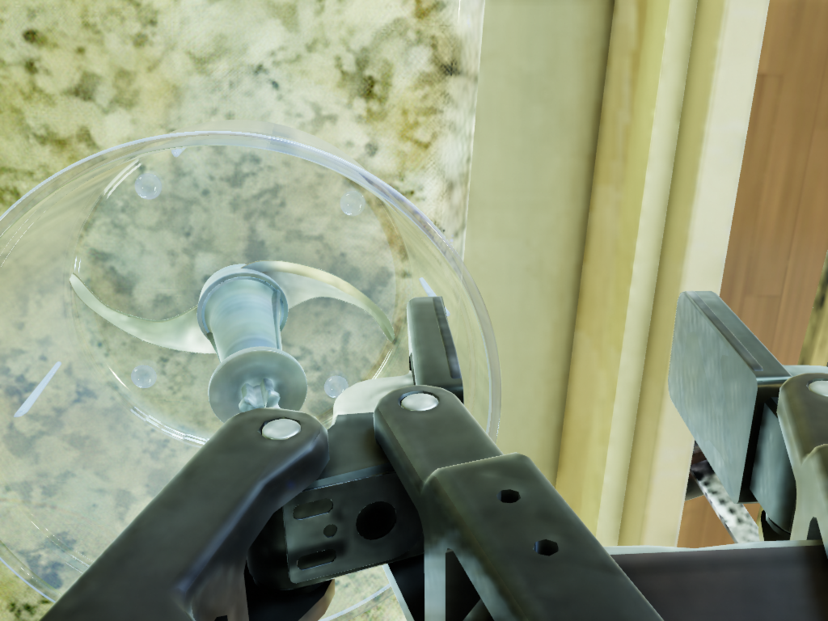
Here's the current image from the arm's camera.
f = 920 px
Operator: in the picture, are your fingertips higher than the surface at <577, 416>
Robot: yes
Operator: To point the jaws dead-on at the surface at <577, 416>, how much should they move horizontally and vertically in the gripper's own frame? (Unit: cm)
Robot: 7.0 cm to the right; 17.0 cm down
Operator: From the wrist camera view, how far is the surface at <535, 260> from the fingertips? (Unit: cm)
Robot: 31.0 cm
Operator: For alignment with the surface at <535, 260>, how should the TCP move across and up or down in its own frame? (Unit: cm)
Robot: 4.9 cm to the right; 9.2 cm down
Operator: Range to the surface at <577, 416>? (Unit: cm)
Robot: 48.5 cm
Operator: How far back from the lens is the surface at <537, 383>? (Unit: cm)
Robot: 50.0 cm
